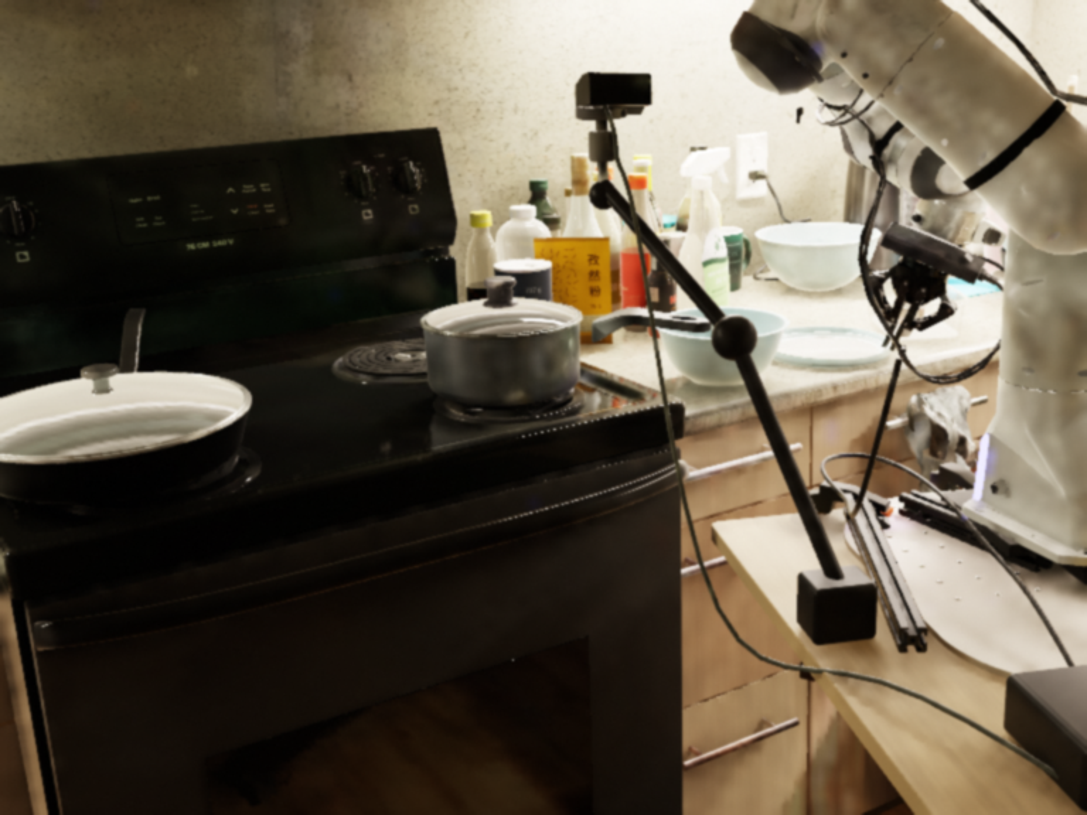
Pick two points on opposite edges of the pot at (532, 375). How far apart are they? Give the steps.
Actual size ≈ 18.1 cm
Edges: (427, 369), (580, 362)
Size in the image = sqrt((580 - 427)^2 + (369 - 362)^2) = 153 px
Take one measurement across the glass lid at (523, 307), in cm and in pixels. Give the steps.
Actual size ≈ 16.6 cm
Edges: (441, 307), (574, 307)
Size in the image = 574 - 441 = 133 px
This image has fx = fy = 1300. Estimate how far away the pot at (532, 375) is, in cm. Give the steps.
Distance = focal length * actual size / size in the image = 1300 * 18.1 / 153 = 153.8 cm
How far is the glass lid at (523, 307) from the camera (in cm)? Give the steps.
Distance = focal length * actual size / size in the image = 1300 * 16.6 / 133 = 162.3 cm
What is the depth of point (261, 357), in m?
1.80
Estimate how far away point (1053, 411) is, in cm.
127.6
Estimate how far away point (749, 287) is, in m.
2.34
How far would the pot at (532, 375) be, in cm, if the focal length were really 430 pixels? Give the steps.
Distance = focal length * actual size / size in the image = 430 * 18.1 / 153 = 50.9 cm
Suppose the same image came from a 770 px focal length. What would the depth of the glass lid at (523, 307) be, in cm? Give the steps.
Distance = focal length * actual size / size in the image = 770 * 16.6 / 133 = 96.1 cm
